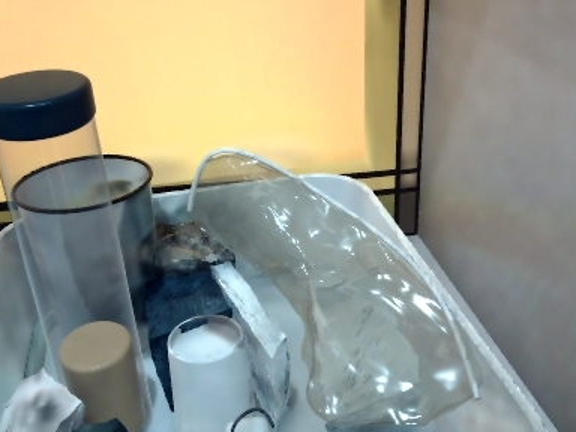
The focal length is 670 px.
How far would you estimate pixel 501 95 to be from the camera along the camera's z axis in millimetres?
401

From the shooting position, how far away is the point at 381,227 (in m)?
0.445

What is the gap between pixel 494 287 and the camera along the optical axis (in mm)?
447

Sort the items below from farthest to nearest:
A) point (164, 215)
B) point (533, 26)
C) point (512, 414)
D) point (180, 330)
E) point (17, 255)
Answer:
point (164, 215)
point (17, 255)
point (180, 330)
point (533, 26)
point (512, 414)

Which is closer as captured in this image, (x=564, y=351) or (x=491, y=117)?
(x=564, y=351)

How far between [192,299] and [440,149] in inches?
8.96

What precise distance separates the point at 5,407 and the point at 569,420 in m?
0.303

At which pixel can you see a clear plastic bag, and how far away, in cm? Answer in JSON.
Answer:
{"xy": [375, 326], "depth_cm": 32.6}

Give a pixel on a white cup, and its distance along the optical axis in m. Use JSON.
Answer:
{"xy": [195, 354], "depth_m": 0.368}

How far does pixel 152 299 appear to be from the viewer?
410 mm

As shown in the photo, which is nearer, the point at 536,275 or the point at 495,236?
the point at 536,275

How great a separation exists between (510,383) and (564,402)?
100 millimetres

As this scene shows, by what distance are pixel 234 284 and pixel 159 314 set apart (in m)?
0.049

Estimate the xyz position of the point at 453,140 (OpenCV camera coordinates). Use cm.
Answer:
(12.0, -5.5, 48.3)

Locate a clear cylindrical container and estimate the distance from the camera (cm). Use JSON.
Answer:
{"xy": [66, 300], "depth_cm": 32.7}

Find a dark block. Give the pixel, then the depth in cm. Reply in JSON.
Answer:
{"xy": [185, 299], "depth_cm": 40.7}

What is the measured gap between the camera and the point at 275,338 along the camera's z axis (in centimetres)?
36.5

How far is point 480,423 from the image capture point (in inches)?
12.84

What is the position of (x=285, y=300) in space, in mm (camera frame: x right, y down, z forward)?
(-2, 63, 503)

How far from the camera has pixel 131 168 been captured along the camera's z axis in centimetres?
45.4

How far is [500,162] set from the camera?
16.33 inches
